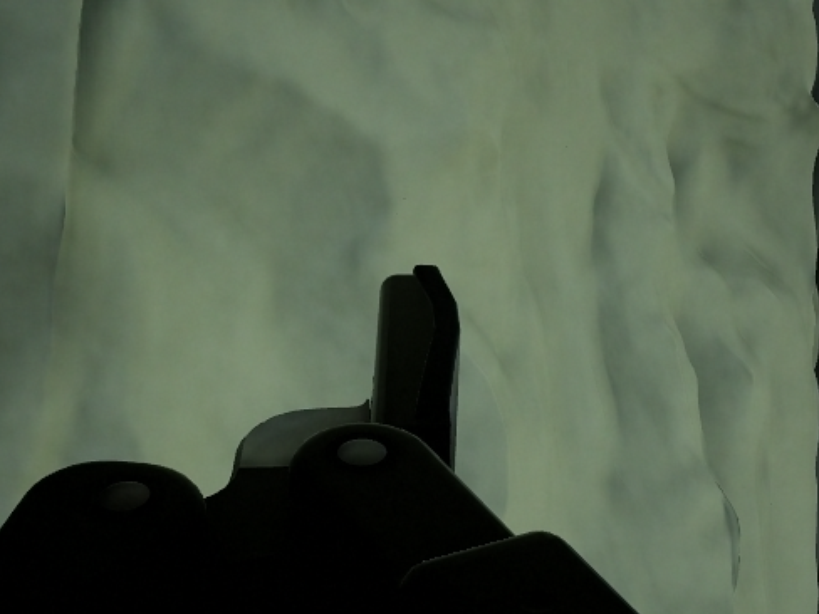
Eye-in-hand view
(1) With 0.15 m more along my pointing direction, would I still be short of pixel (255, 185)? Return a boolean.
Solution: False
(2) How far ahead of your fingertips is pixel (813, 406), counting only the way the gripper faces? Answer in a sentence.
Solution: The along-axis distance from the fingertips to pixel (813, 406) works out to 0.207 m.
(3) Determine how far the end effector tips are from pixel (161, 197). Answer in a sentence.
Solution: From the fingertips, the distance to pixel (161, 197) comes to 0.104 m.
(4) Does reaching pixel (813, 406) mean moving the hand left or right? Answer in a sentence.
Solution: With respect to the fingers, pixel (813, 406) is located on the right.
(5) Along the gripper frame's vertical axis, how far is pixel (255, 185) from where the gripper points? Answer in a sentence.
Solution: The TCP, moving up or down in gripper coordinates to center on pixel (255, 185), needs to go 0.010 m down.
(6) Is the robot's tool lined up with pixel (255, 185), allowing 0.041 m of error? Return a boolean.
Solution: False
